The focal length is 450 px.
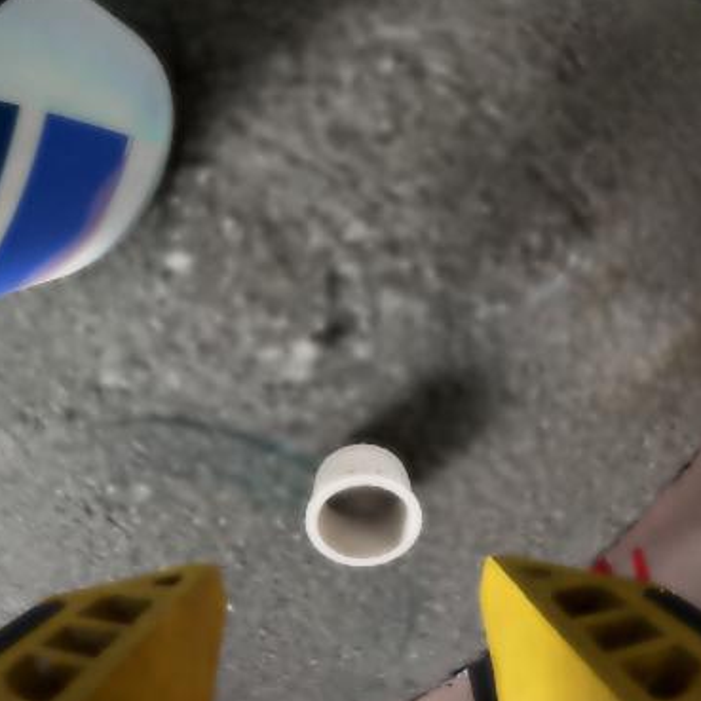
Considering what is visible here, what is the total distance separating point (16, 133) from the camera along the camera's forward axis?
0.044 meters

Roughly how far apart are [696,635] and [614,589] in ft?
0.064

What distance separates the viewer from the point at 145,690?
4.8 centimetres

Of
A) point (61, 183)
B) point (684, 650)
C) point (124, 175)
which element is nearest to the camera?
point (684, 650)

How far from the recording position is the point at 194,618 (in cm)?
7.1

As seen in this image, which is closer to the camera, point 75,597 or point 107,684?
point 107,684

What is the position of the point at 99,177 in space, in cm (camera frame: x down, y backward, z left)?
(-3.4, -7.2, 4.7)

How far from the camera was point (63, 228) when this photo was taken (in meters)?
0.070

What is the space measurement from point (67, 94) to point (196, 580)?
8.8cm

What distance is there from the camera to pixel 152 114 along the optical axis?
0.276 feet

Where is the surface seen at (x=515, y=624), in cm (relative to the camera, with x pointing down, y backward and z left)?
(4.8, -6.6, -3.0)

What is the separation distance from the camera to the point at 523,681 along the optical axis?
5.8 cm

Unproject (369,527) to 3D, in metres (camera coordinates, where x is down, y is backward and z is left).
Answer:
(0.054, -0.129, -0.006)

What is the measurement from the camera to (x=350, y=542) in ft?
0.401

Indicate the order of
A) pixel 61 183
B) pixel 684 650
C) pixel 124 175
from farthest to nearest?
pixel 124 175 > pixel 61 183 > pixel 684 650

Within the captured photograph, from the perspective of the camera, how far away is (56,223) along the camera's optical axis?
66 mm

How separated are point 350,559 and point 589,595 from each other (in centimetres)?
7.0

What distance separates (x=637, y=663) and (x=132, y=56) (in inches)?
5.31

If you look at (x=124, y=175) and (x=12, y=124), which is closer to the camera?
(x=12, y=124)

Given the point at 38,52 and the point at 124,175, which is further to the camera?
the point at 124,175

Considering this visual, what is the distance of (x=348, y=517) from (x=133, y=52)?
0.454 ft

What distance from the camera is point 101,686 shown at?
1.52 inches

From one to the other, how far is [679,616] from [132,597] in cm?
9.2
